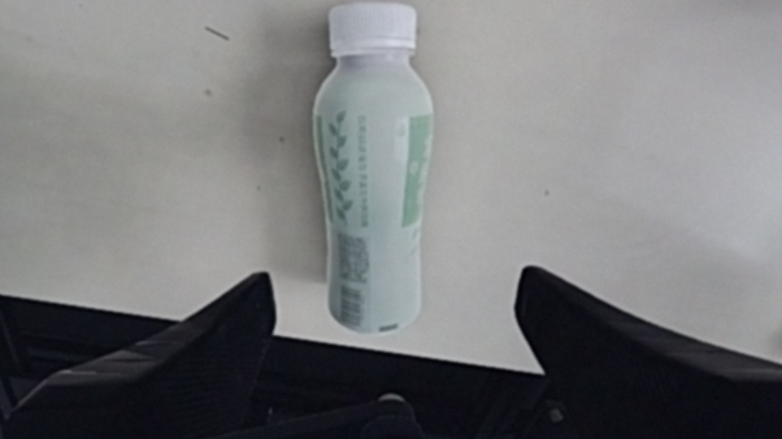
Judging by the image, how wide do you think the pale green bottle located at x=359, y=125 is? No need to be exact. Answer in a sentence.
I'd estimate 2 inches.
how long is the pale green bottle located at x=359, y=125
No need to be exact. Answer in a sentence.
I'd say 6 inches.
